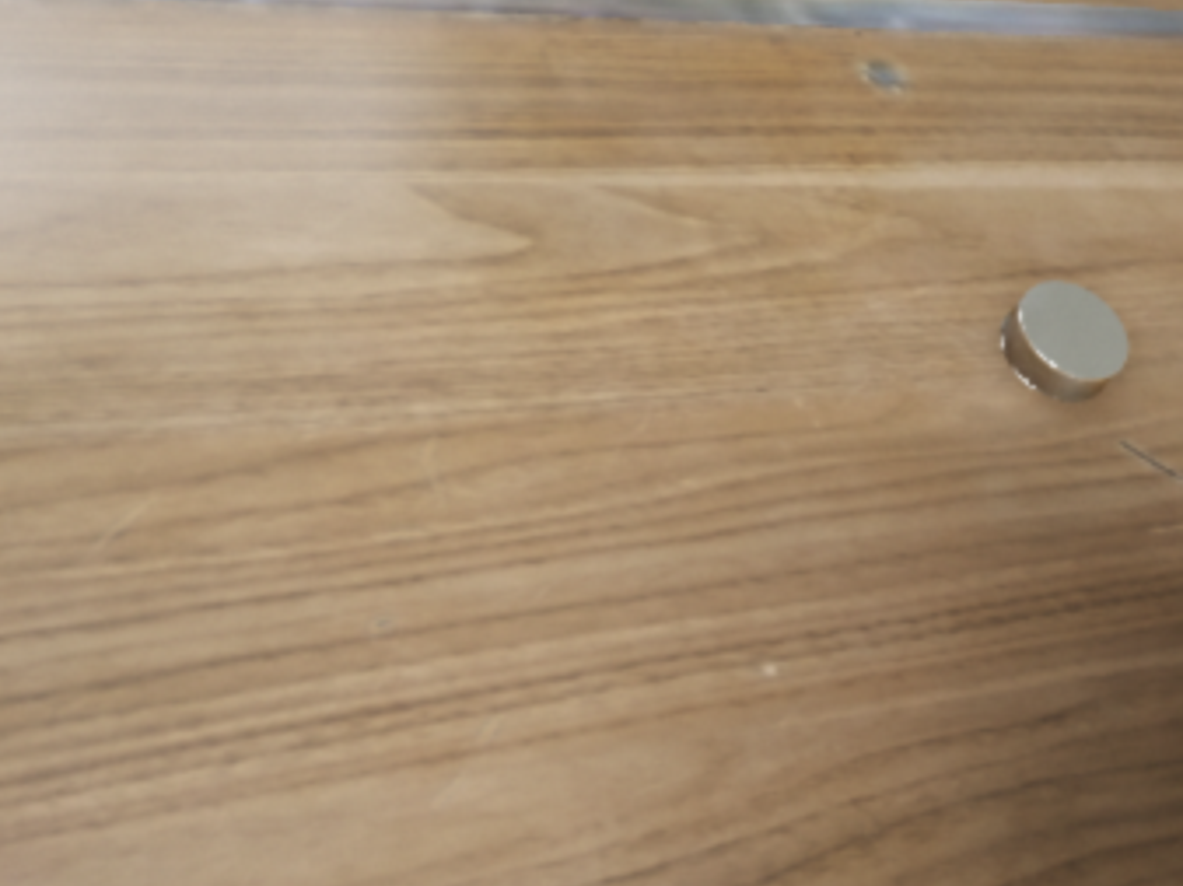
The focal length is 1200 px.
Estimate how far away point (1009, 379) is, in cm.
37.3
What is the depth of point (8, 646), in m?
0.26
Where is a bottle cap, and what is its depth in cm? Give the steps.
Pixel: (1051, 330)
Edges: (1018, 301), (1109, 381)
Span in pixels = sqrt((1109 - 1018)^2 + (381 - 301)^2) = 121 px
True span: about 3.7 cm
Depth = focal length * true span / span in pixels = 1200 * 3.7 / 121 = 36.7 cm
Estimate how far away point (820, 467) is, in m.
0.34
